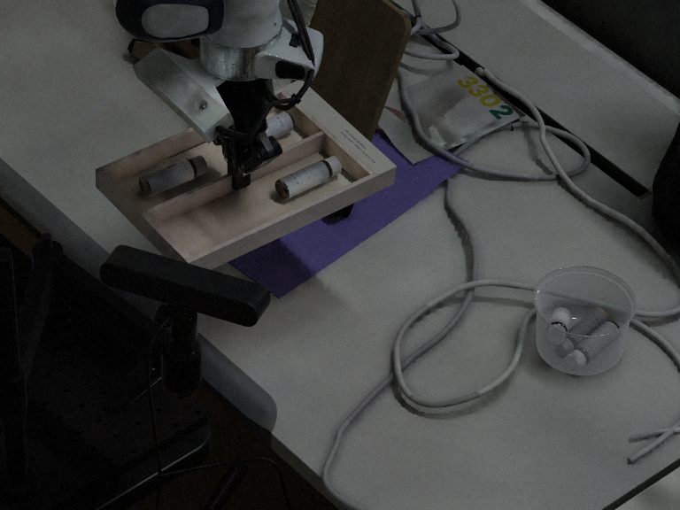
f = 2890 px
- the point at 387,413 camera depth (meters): 3.22
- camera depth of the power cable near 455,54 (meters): 3.63
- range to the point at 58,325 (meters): 3.25
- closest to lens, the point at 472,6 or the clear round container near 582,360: clear round container near 582,360
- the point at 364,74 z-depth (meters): 3.39
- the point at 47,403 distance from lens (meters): 3.17
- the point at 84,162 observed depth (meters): 3.51
